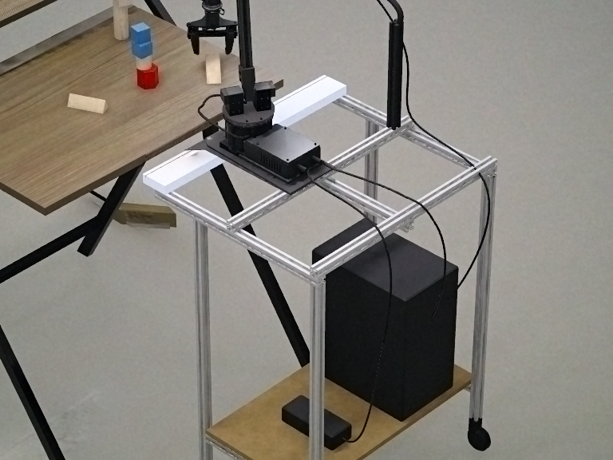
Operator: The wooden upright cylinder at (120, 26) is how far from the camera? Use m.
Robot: 4.92
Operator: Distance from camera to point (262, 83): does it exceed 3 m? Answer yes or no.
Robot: Yes
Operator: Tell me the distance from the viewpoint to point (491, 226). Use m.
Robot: 4.69
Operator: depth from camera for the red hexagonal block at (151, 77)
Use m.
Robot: 4.77
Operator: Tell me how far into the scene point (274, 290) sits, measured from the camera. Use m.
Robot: 5.14
